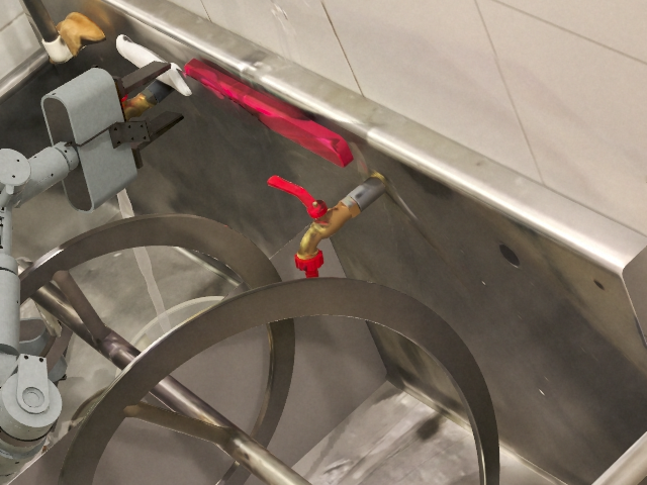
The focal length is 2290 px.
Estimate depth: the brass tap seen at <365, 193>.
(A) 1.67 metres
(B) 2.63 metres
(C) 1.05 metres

B

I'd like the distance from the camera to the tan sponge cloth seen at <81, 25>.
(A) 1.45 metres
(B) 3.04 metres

B

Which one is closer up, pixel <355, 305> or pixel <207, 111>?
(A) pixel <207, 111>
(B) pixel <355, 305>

B

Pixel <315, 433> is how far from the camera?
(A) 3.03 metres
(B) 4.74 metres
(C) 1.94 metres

A

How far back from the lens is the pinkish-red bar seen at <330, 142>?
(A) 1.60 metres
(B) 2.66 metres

B

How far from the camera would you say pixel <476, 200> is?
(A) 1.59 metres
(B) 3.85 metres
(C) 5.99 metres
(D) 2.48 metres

D

